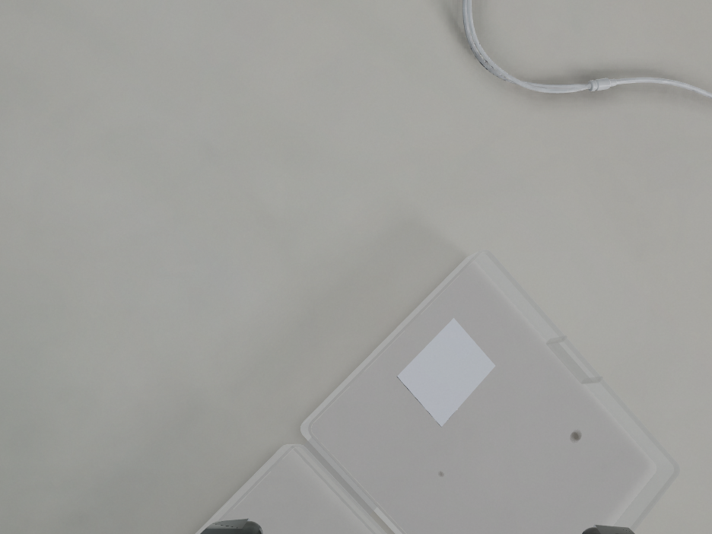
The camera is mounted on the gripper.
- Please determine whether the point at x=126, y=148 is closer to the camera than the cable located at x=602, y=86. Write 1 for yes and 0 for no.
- 1
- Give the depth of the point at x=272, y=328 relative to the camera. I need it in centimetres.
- Around 31.9 cm.
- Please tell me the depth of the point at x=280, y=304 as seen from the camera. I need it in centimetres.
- The depth is 32.2 cm.
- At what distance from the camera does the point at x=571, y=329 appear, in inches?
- 13.9 in from the camera.
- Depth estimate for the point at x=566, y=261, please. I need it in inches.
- About 14.0 in.
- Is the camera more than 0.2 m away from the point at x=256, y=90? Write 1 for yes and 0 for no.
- 1
